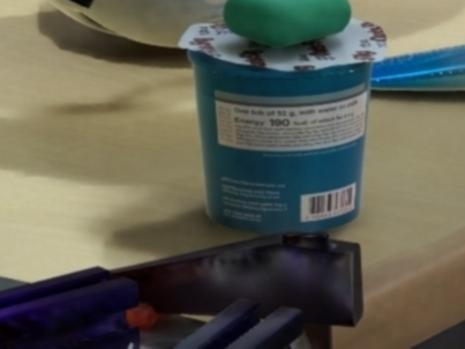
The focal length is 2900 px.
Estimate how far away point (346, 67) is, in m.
1.31
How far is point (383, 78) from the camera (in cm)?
155.6
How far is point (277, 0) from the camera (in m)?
1.32
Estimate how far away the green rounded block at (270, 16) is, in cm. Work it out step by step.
Actual size: about 5.7 cm
Edge pixels: (227, 26), (348, 0)
Size in pixels = sqrt((348 - 227)^2 + (26 - 0)^2) = 124 px
Depth = focal length * actual size / size in pixels = 2900 * 5.7 / 124 = 133.3 cm
